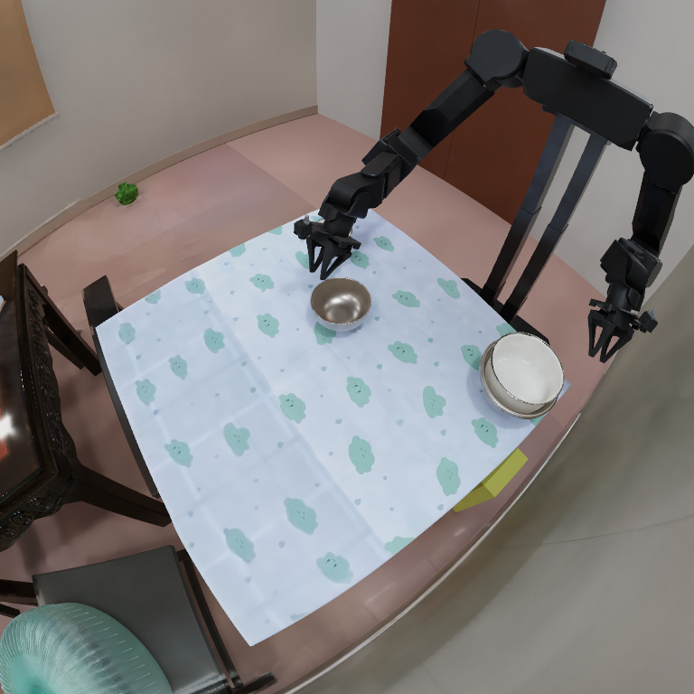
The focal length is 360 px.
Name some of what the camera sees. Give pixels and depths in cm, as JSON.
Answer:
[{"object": "large white enamel bowl", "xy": [534, 378], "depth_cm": 68.9}, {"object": "small metallic bowl", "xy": [332, 303], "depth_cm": 80.9}, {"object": "steel bowl", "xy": [545, 409], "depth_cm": 61.3}]

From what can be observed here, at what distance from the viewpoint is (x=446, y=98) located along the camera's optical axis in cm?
65.3

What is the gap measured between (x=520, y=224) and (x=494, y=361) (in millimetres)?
465

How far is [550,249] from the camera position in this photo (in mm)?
874

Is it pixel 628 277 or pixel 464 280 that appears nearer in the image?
pixel 628 277

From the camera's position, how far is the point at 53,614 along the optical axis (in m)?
0.549

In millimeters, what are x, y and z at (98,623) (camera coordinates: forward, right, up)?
(617, -694, -772)

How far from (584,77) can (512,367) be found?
618 millimetres

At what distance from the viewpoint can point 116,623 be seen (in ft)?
2.229

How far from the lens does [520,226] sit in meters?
0.905

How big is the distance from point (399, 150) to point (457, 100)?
0.183 meters

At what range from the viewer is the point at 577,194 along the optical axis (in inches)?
28.11

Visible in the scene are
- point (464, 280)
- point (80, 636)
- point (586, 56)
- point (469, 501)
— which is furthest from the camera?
point (464, 280)

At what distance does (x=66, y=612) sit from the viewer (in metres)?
0.591

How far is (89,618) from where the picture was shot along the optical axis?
0.618m

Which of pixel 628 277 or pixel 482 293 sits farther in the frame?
pixel 482 293

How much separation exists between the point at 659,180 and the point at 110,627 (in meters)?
1.703

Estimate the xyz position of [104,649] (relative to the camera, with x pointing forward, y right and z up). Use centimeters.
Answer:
(53.5, -62.2, -77.5)
